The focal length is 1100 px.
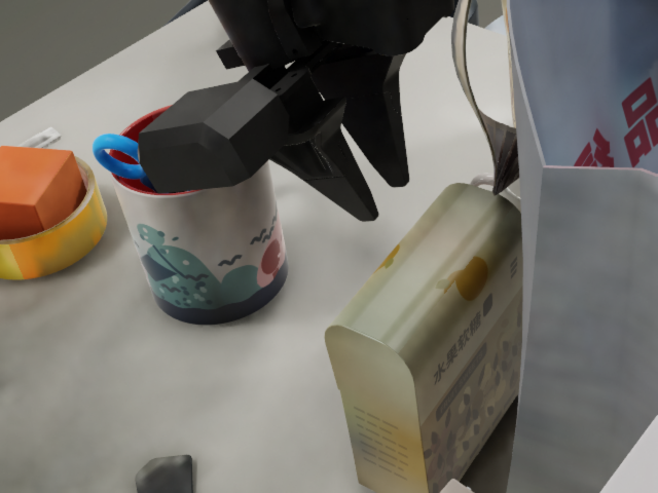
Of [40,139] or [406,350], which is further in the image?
[40,139]

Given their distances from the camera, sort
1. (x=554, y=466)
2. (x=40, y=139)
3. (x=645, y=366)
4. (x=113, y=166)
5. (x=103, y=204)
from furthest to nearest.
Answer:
1. (x=40, y=139)
2. (x=103, y=204)
3. (x=113, y=166)
4. (x=554, y=466)
5. (x=645, y=366)

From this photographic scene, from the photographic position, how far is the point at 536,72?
16.34 inches

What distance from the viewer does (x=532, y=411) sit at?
1.113 ft

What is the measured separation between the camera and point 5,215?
2.101ft

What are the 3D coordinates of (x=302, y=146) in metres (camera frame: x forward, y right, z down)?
(0.507, -0.012, -0.046)

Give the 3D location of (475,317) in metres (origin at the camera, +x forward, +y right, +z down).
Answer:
(0.462, 0.062, 0.030)

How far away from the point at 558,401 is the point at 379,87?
0.748ft

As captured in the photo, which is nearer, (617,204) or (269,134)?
(617,204)

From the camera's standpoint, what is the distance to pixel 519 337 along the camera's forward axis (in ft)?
1.695

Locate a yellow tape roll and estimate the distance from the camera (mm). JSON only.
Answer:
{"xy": [84, 228], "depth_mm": 654}

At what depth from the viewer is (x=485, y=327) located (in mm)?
475

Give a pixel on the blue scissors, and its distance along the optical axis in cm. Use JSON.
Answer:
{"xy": [119, 166], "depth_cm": 55.5}

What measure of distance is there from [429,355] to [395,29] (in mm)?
130

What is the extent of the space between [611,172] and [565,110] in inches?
7.27

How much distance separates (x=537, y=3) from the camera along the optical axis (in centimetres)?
41.6

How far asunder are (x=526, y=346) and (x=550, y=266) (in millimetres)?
35

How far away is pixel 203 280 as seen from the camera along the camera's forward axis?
58.0cm

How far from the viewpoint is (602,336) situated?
12.03 inches
